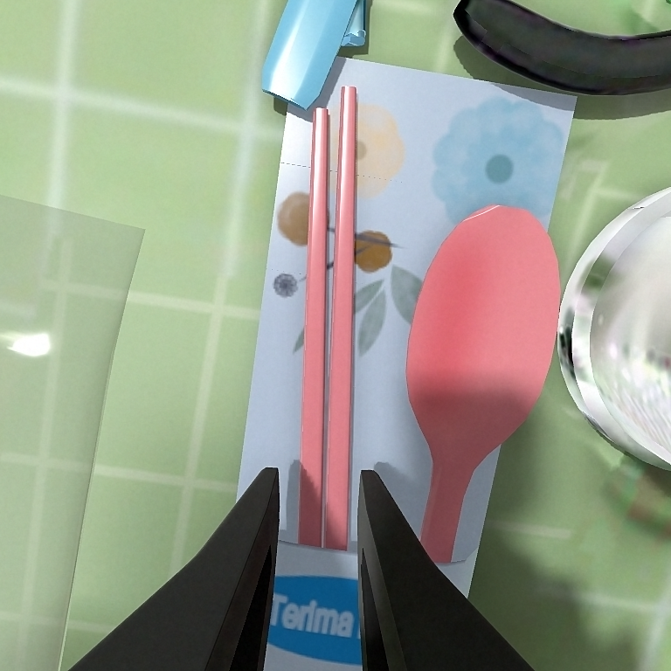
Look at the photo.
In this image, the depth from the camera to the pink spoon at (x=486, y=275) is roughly 11.6 cm.
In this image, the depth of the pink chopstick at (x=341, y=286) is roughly 11.6 cm.
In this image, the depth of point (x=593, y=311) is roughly 11.3 cm.
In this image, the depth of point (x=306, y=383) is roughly 11.9 cm.
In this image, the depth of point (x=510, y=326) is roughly 11.8 cm.
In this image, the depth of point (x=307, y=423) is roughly 12.0 cm.
